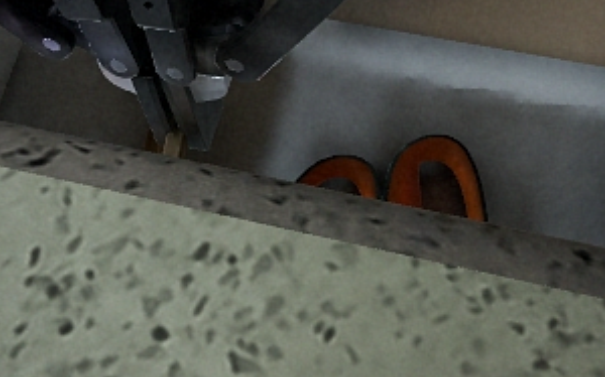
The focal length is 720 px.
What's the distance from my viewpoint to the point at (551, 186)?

It's about 272 mm away.

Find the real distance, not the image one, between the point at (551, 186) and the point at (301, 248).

About 166 mm.

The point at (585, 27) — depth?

Maybe 265 mm.

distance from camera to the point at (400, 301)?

Around 130 mm.

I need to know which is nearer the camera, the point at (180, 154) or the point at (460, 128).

Should be the point at (180, 154).

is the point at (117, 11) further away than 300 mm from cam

Nope.

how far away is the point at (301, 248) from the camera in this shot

134 mm.

